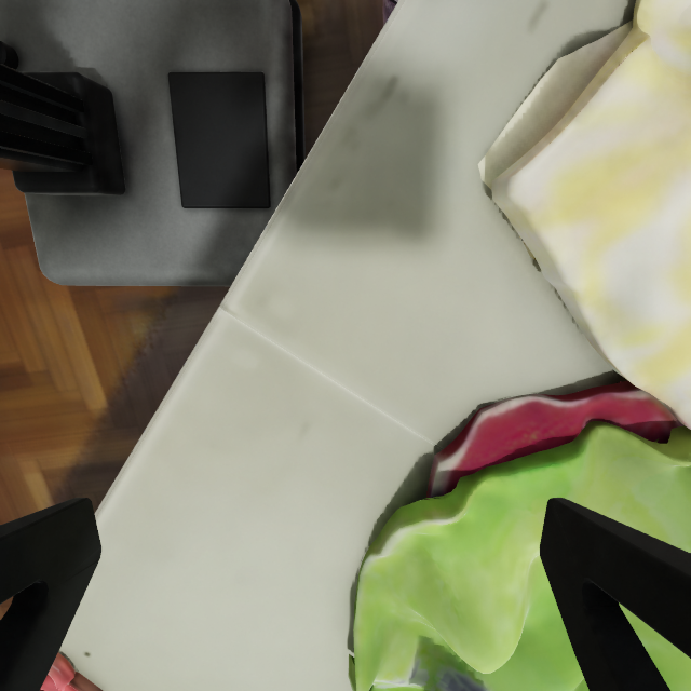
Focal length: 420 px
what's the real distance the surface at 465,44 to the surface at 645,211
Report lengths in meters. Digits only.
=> 0.111
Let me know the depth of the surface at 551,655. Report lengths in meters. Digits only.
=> 0.248
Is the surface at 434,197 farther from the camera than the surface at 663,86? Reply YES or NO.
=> YES.
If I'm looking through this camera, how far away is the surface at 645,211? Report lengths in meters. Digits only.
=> 0.155
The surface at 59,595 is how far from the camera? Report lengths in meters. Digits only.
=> 0.073
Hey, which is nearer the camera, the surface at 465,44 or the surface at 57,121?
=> surface at 465,44
